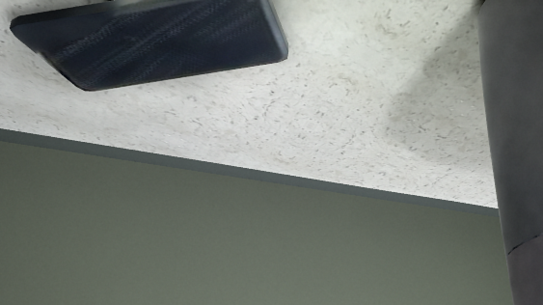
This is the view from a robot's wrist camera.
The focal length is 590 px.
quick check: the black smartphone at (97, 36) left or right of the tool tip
Left
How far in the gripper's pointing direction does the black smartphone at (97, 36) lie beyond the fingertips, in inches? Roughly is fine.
11in
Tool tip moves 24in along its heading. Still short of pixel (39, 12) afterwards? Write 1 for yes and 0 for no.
0
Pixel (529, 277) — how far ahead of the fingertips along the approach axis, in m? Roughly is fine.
0.11m
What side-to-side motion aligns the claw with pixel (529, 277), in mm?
119mm to the right
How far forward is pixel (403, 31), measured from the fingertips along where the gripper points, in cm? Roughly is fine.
30cm
